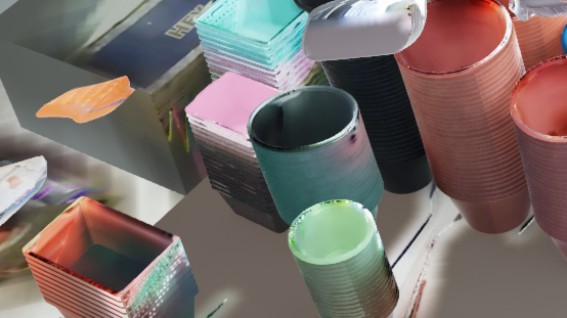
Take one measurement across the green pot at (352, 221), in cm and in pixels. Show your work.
Physical span ≈ 21.8 cm
Edges: (289, 245), (373, 217)
Span in pixels = √((373 - 289)² + (245 - 217)²) = 89 px
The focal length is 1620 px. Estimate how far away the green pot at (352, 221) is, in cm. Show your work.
Distance = focal length · physical span / span in pixels = 1620 · 21.8 / 89 = 396.8 cm
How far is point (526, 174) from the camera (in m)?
4.11
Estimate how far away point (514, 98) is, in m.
4.03
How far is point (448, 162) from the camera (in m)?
4.24
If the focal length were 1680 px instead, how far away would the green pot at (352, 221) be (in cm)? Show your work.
Distance = focal length · physical span / span in pixels = 1680 · 21.8 / 89 = 411.5 cm
